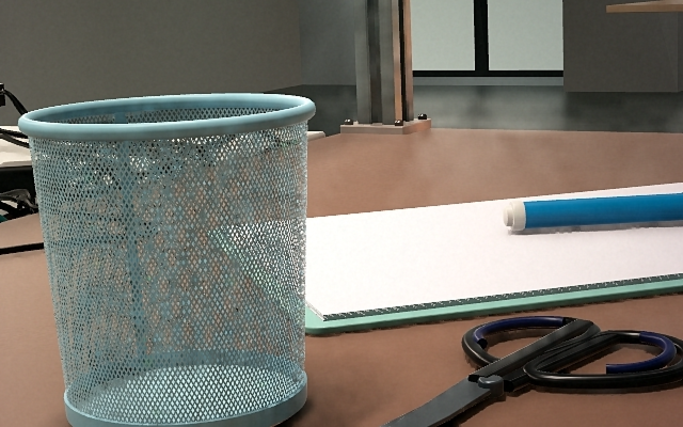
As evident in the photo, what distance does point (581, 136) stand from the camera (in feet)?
3.564

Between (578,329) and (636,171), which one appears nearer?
(578,329)

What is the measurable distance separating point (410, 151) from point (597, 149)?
0.485 feet

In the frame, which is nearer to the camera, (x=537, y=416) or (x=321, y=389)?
(x=537, y=416)

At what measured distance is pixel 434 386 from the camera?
1.460ft

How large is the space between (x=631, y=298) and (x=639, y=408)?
0.467 ft

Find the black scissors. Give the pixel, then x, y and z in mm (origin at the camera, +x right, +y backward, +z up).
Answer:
[515,365], at (60, -444, -52)

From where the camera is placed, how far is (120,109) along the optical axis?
45.4cm

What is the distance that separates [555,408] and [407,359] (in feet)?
0.248

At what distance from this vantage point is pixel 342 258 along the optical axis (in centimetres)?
62.3

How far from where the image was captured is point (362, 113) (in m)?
1.180

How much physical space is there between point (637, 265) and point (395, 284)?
11.2 cm

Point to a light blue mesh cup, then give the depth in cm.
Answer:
(208, 383), 39.3 cm

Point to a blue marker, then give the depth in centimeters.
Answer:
[555,210], 66.2 centimeters

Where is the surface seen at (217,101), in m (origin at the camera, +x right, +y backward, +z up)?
(-0.044, -0.458, 0.040)

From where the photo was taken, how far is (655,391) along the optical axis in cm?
43.1

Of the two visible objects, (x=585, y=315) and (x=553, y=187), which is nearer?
(x=585, y=315)

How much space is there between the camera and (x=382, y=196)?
83.0 cm

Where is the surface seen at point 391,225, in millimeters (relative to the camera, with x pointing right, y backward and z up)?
(27, -700, -7)

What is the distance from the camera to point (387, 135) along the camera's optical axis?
3.769ft
